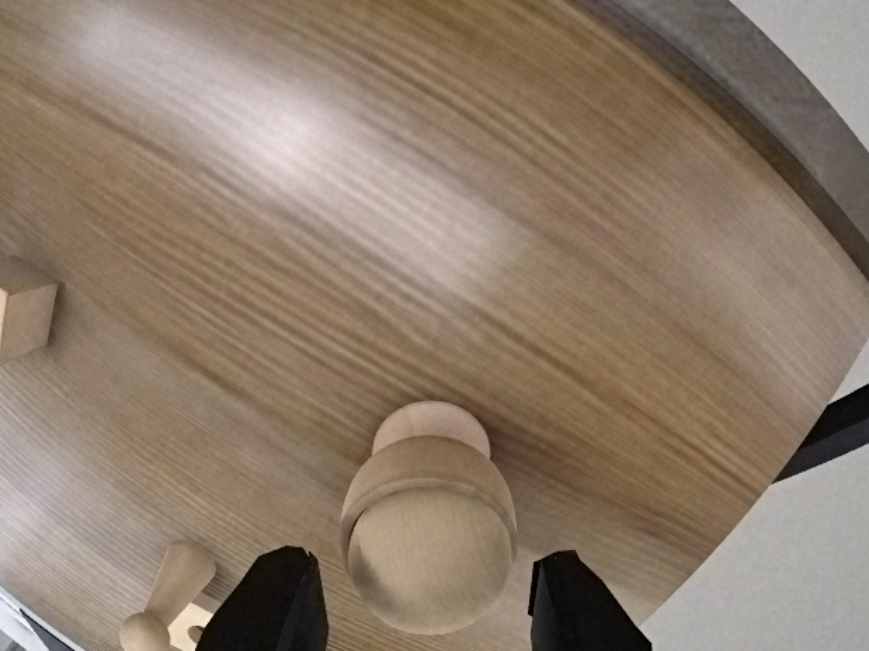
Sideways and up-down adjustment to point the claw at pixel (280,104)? 50 mm left; 121 mm up
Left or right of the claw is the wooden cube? left
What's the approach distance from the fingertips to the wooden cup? 62 mm
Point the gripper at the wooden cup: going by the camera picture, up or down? up
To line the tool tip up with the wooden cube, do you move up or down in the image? up
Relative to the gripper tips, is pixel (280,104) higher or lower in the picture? higher
